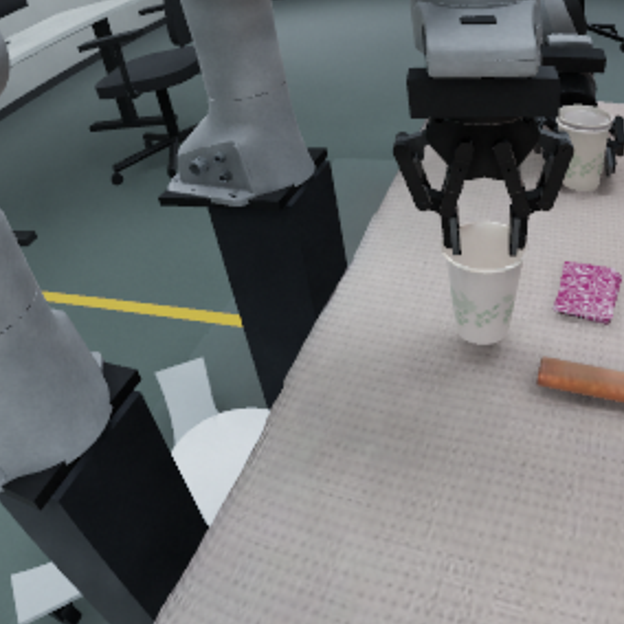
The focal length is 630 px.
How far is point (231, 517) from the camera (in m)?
0.476
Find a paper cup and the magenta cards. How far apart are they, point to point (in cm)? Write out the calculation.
Paper cup: pixel (473, 302), depth ≈ 49.9 cm
Magenta cards: pixel (596, 284), depth ≈ 58.3 cm
Offset in the image plane ≈ 16.3 cm
Depth offset = 58.3 - 49.9 = 8.4 cm
Straight-line distance = sqrt(offset in the image plane^2 + depth offset^2) = sqrt(16.3^2 + 8.4^2) = 18.3 cm
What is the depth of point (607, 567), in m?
0.379
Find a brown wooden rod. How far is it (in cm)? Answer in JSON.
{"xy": [618, 385], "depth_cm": 46.5}
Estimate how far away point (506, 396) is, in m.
0.512
